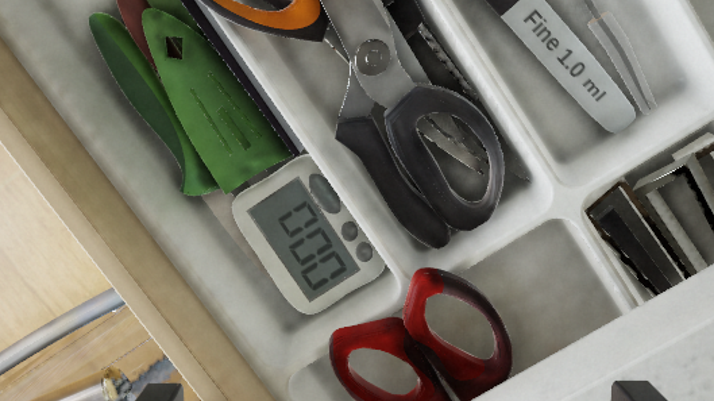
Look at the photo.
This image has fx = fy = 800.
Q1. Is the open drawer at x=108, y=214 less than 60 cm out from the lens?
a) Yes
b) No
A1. a

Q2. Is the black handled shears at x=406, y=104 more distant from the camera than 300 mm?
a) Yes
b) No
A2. a

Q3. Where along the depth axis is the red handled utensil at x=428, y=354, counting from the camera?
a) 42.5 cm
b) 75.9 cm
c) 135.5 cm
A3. a

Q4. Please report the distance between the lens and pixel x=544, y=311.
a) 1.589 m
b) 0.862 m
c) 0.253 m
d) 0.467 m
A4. d

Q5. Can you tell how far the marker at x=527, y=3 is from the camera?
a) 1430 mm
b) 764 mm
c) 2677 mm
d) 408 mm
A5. d

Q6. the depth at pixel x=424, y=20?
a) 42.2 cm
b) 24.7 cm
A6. a

